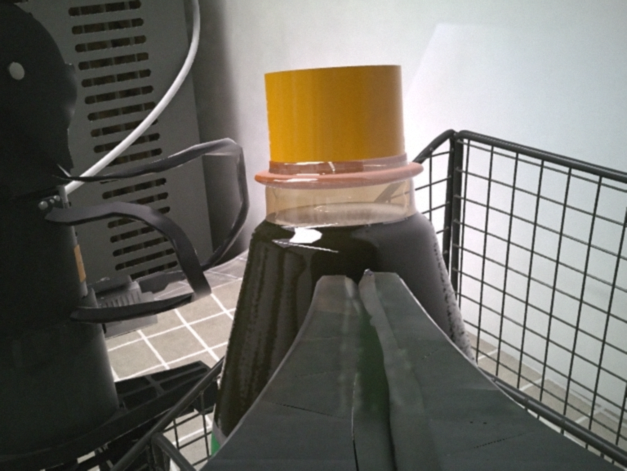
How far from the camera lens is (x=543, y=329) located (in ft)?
1.759

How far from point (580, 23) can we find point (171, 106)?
0.448 m

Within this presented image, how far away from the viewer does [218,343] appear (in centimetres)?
61.2

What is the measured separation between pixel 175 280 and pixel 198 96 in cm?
55.4

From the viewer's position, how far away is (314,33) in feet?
2.197

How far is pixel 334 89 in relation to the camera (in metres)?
0.119

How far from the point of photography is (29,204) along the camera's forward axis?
0.299 metres

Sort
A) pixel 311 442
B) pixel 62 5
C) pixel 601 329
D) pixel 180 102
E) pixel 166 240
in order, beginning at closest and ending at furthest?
pixel 311 442, pixel 601 329, pixel 62 5, pixel 180 102, pixel 166 240

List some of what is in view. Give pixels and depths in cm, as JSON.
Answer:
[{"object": "black wire rack", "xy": [455, 166], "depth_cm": 32.5}]

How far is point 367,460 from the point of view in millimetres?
64

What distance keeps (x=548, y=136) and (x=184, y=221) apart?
45.2cm

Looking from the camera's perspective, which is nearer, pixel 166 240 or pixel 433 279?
pixel 433 279

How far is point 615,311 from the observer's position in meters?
0.478

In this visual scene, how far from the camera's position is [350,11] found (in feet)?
2.028

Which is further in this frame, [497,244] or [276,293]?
[497,244]

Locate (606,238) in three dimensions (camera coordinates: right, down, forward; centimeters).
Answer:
(19.2, 0.2, 46.9)

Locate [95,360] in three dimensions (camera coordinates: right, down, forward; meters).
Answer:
(-0.088, 0.050, 0.289)

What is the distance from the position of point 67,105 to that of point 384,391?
23.2 centimetres
